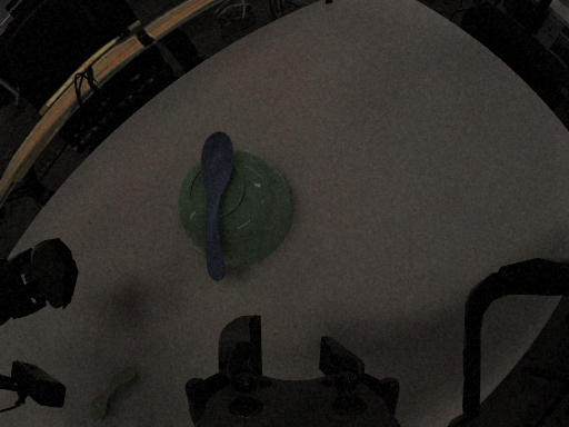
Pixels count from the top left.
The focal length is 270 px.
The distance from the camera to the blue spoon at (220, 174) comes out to 281 mm.
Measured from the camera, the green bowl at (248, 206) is 276 mm away.
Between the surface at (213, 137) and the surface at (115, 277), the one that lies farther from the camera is the surface at (115, 277).
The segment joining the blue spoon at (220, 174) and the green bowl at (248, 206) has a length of 47 mm.
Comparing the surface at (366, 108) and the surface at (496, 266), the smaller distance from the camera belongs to the surface at (496, 266).
